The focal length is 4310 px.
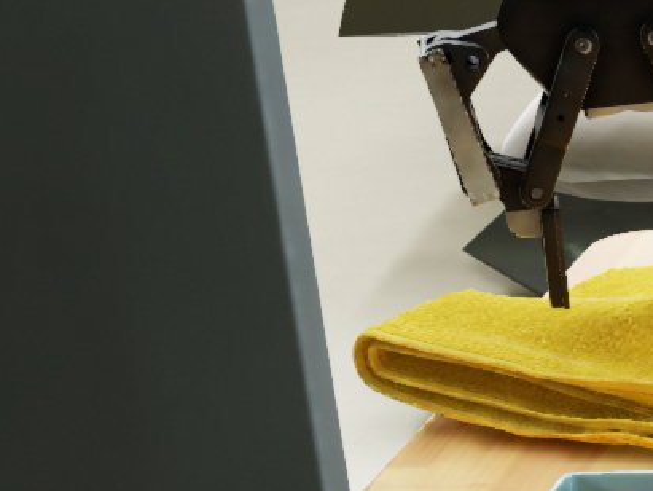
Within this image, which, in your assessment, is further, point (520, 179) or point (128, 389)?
point (520, 179)

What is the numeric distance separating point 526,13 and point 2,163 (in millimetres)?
889

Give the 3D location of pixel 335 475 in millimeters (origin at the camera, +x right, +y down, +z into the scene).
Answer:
(1, 36, 667)

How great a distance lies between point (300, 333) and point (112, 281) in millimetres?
31

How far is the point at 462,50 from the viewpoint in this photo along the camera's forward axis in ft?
5.06

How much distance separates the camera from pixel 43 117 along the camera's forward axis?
659 millimetres

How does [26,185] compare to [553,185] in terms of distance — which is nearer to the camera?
[26,185]

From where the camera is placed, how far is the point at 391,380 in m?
1.58

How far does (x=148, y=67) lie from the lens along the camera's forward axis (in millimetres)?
651

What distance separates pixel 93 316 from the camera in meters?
0.67

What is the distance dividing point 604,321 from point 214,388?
92.8cm

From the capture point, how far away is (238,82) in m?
0.65

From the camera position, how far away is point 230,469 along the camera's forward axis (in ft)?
2.19

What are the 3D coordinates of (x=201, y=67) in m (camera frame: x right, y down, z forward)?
(-0.019, -0.027, 0.648)

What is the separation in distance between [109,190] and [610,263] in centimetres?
110.6

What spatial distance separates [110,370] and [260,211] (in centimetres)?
3.8

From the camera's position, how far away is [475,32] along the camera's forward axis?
1550 millimetres

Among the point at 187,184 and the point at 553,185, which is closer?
the point at 187,184

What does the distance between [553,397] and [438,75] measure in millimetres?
126

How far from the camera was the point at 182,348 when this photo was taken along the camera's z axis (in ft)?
2.18

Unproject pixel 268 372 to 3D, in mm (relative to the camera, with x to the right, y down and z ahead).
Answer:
(-9, 19, 660)
